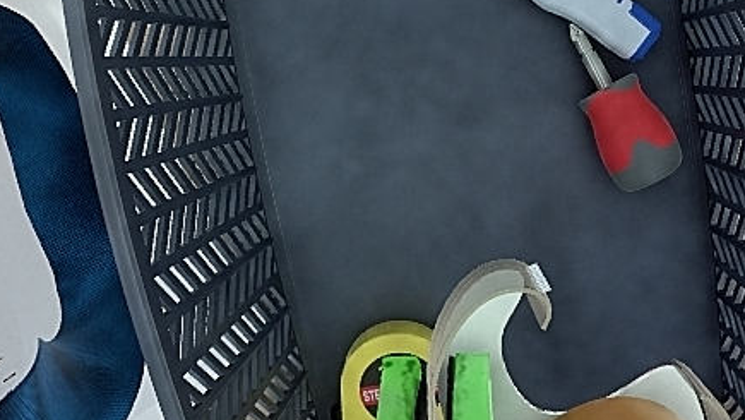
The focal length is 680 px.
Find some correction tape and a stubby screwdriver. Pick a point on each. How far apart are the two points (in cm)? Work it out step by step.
Correction tape: pixel (622, 31), depth ~ 28.4 cm
Stubby screwdriver: pixel (636, 165), depth ~ 27.5 cm
Gap in the image plane ~ 5.9 cm
Depth gap = 28.4 - 27.5 = 0.9 cm
Distance = sqrt(gap in the image plane**2 + depth gap**2) = sqrt(5.9**2 + 0.9**2) = 6.0 cm
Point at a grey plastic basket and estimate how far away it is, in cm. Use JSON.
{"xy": [487, 141], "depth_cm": 30.7}
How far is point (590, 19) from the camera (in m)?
0.28
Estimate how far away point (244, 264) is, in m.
0.27
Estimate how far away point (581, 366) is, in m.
0.33
